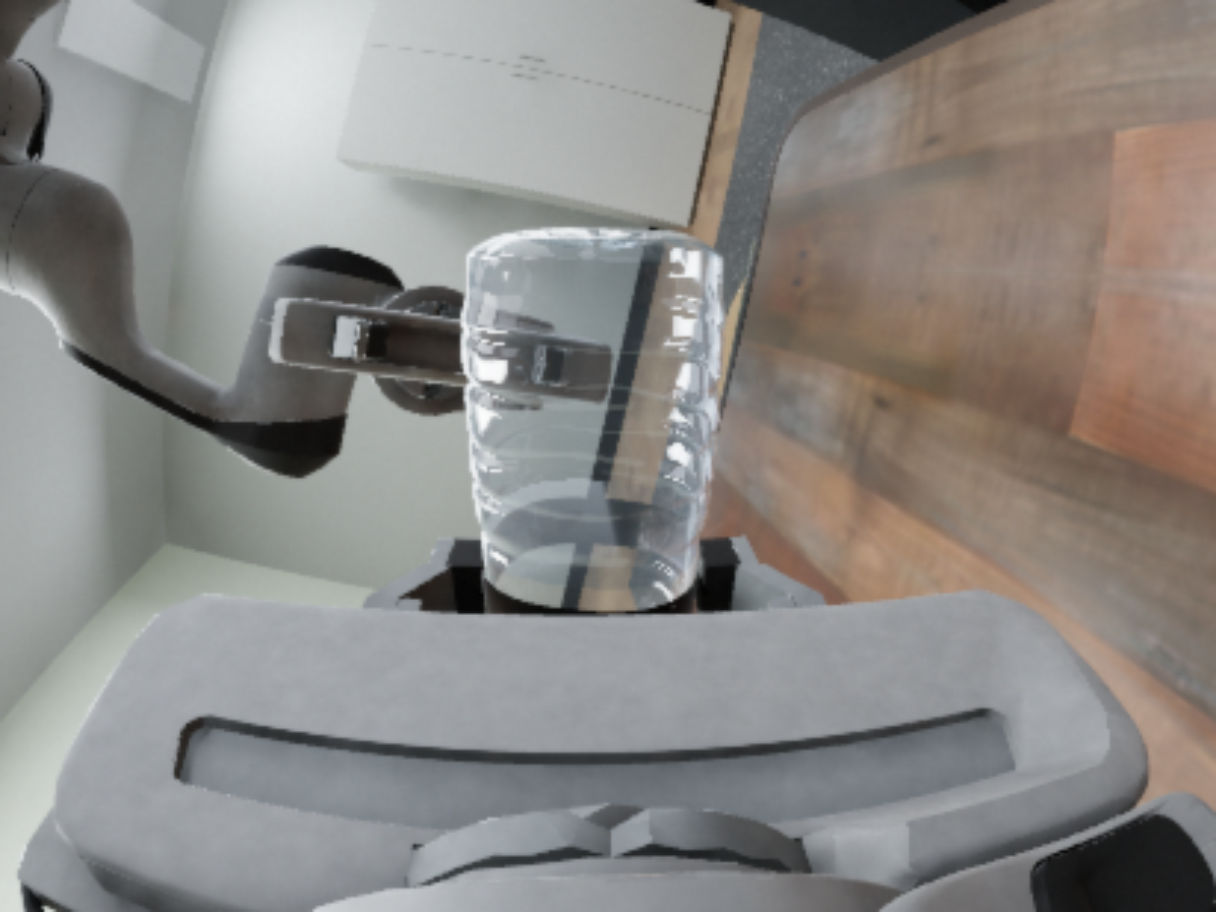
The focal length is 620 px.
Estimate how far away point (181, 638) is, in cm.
10.4
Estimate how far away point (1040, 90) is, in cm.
16.8
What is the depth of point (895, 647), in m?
0.104
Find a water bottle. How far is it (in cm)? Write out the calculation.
Location: (579, 411)
Opposite edges: (466, 422), (719, 422)
Span in the image = 719 − 466 = 253 px
Physical span ≈ 5.4 cm
Depth = focal length × physical span / span in the image = 620 × 5.4 / 253 = 13.2 cm
